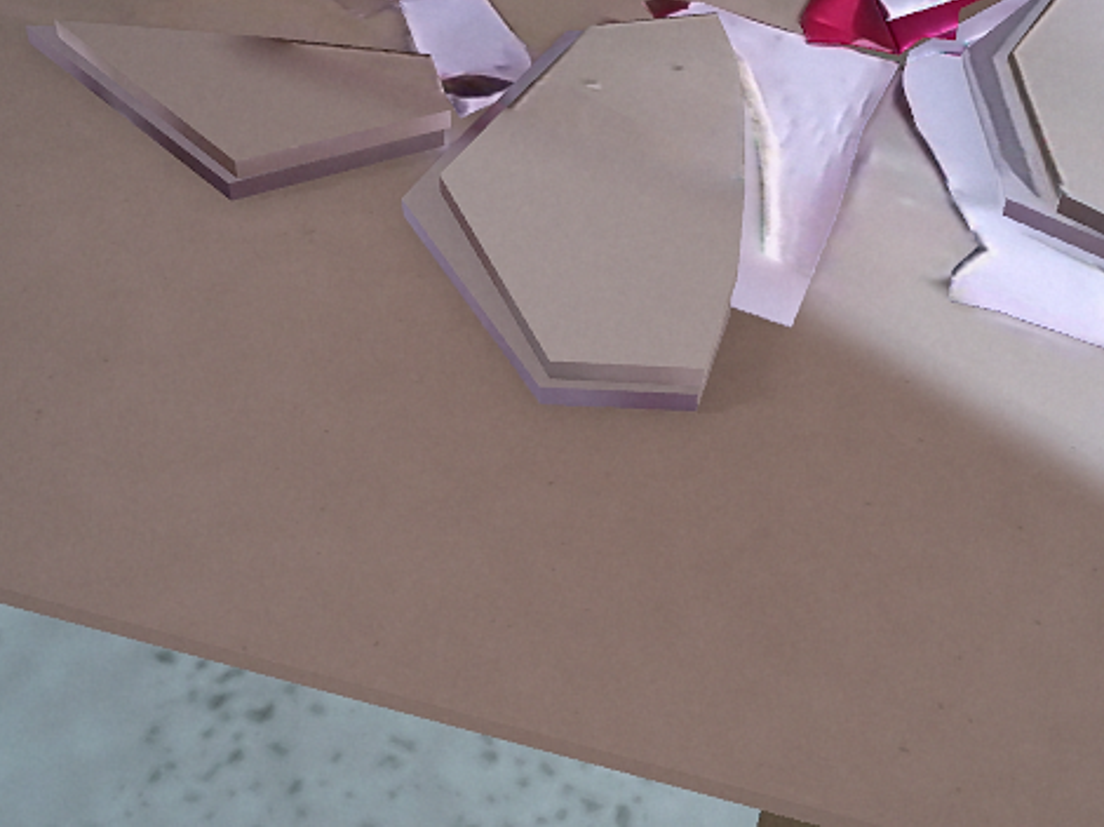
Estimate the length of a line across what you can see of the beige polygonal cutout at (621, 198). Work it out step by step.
Physical size ~ 21.2 cm
Opposite edges: (443, 198), (744, 198)
Apparent size = 744 - 443 = 301 px
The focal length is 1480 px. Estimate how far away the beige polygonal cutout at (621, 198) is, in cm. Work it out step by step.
Distance from the camera = focal length * physical size / apparent size = 1480 * 21.2 / 301 = 104.2 cm
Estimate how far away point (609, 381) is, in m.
0.940
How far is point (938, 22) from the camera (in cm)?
129.1
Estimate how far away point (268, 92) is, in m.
1.106
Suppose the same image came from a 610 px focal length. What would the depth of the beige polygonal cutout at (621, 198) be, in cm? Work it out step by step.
Distance from the camera = focal length * physical size / apparent size = 610 * 21.2 / 301 = 43.0 cm
